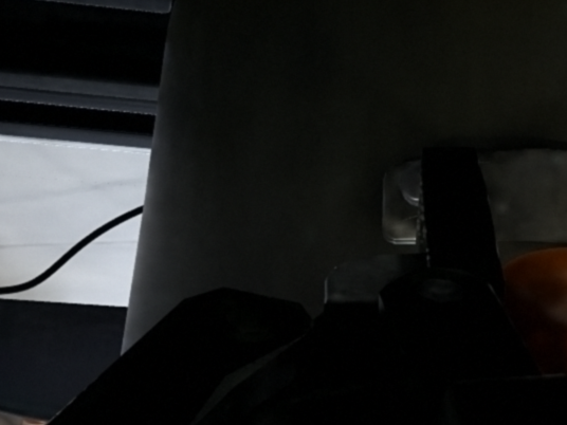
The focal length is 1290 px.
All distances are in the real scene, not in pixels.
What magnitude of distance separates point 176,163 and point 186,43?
0.029 metres

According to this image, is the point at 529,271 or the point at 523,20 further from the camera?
the point at 523,20

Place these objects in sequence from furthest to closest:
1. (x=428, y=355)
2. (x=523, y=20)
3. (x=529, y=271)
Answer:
(x=523, y=20)
(x=529, y=271)
(x=428, y=355)

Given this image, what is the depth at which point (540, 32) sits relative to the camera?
22.7 centimetres

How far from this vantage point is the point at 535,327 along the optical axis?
135mm

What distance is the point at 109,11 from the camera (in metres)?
0.456

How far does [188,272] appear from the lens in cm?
24.1

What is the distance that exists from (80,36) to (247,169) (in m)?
0.237

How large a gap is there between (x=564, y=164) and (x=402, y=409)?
0.101 m

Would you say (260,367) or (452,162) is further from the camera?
(452,162)

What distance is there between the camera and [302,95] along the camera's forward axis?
9.30 inches

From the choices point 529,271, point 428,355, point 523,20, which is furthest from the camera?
point 523,20

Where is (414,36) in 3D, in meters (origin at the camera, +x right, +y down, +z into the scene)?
(0.023, -0.032, 0.230)

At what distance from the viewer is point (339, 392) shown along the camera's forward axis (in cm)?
12.0

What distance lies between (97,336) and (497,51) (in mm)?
803

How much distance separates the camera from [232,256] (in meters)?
0.233

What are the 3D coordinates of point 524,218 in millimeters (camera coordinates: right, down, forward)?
(40, 1, 210)

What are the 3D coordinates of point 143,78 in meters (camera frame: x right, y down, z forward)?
(-0.049, -0.046, 0.449)

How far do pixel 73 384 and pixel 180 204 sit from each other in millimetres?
758

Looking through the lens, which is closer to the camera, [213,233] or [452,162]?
[452,162]

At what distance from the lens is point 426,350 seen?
114 millimetres

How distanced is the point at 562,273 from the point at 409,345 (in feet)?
0.137

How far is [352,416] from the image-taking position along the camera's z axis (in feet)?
0.399
